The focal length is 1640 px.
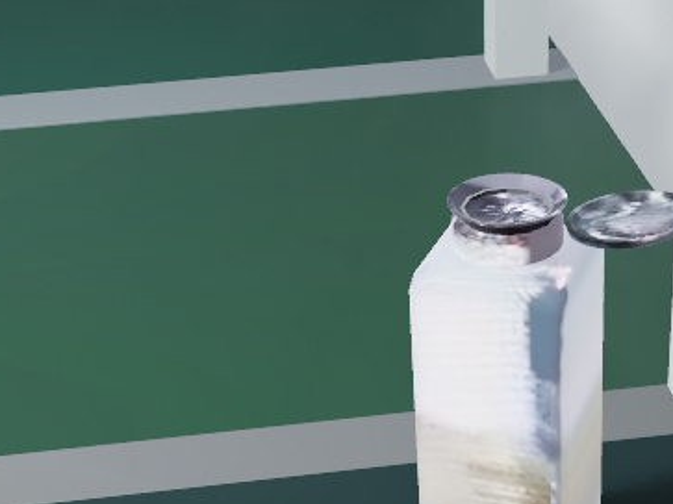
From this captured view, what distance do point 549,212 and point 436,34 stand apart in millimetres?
671

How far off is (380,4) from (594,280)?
2.408 ft

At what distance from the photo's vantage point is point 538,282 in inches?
22.81

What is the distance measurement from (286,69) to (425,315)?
0.62 metres

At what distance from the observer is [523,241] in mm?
581

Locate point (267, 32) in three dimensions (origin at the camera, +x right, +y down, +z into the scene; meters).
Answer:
(-0.053, -0.169, 1.264)

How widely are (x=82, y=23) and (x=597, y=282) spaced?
77.4 cm

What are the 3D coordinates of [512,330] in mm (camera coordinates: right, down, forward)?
(63, 28, 584)

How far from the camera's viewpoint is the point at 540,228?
23.08 inches

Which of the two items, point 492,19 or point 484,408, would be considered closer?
point 484,408

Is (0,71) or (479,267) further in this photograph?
(0,71)

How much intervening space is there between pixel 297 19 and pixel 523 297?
0.74 m

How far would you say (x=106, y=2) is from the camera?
1.34m

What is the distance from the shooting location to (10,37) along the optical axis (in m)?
1.28

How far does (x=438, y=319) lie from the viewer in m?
0.59

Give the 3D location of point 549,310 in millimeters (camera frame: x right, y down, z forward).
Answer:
(75, 21, 575)

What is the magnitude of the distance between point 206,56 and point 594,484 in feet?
2.13

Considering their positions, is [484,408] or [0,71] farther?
[0,71]

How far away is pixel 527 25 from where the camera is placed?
1142 mm

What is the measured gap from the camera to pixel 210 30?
4.178 ft

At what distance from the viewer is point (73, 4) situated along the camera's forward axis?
134.3 centimetres
